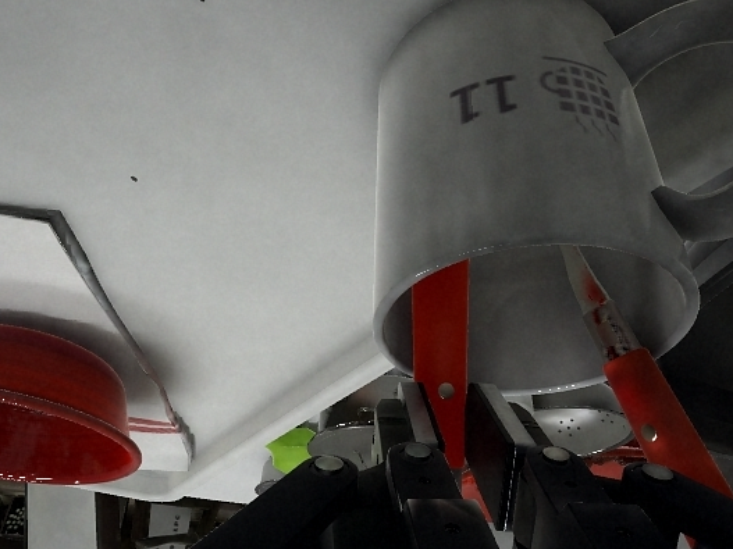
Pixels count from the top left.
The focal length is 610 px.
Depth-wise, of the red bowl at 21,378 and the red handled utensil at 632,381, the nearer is the red handled utensil.
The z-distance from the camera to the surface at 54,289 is 315 mm.
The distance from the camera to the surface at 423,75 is 174 mm.
